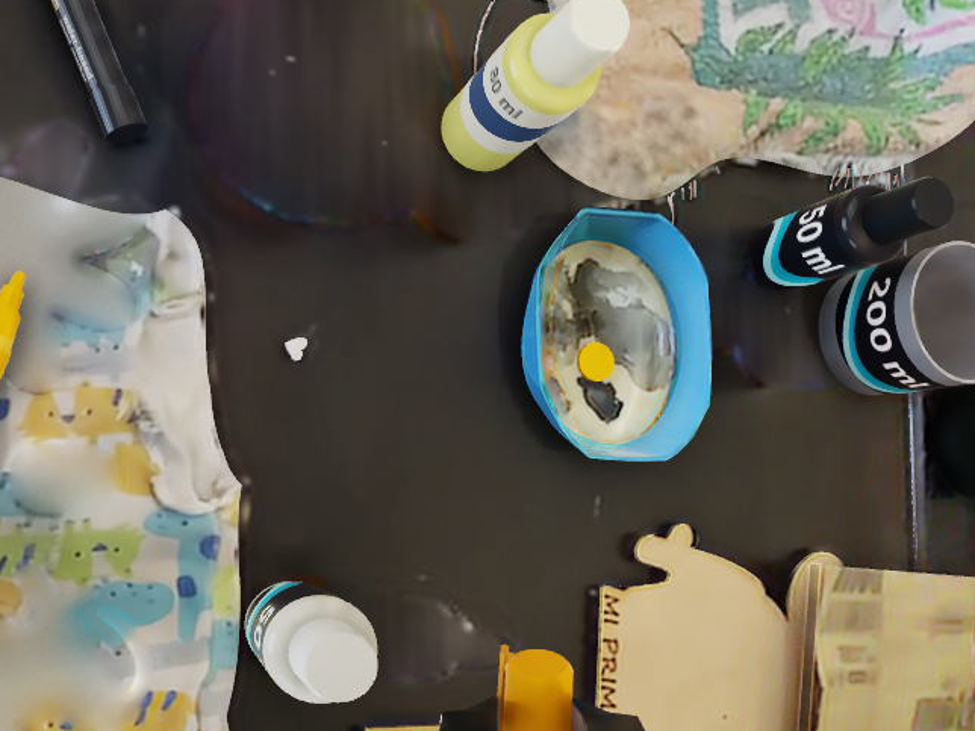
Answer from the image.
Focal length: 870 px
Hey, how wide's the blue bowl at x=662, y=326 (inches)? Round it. 3 inches
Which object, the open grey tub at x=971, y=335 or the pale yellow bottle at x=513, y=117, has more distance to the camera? The open grey tub
